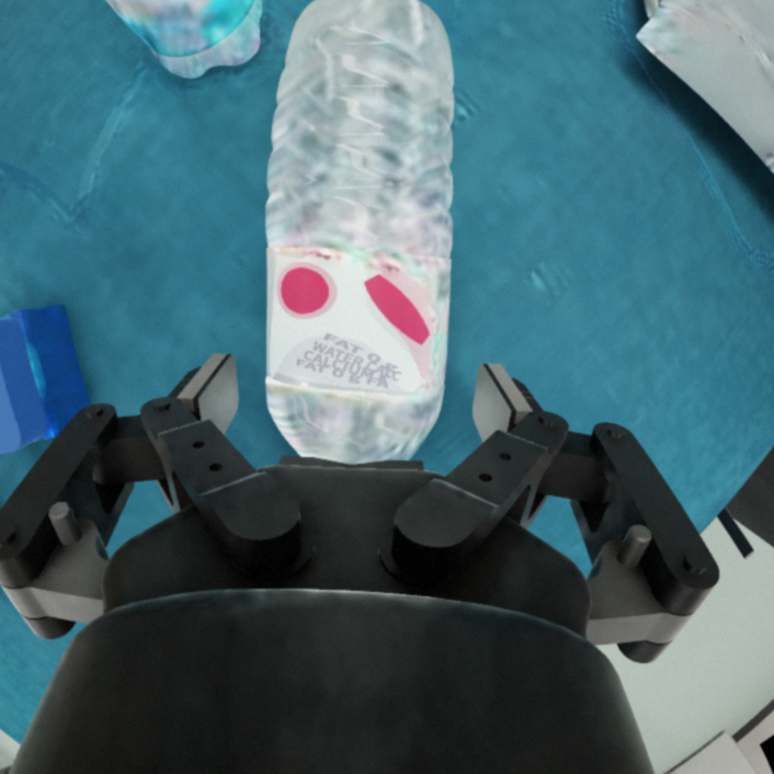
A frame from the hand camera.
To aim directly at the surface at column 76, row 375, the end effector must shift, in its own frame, down.
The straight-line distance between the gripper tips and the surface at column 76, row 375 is 15.3 centimeters.
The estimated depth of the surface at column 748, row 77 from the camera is 13.4 centimeters.
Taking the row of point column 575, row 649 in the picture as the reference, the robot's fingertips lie above it.
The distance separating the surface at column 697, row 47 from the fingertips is 24.3 centimeters.
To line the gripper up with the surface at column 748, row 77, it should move 21.2 centimeters to the right and 15.8 centimeters up.
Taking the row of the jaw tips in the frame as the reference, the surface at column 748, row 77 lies above it.
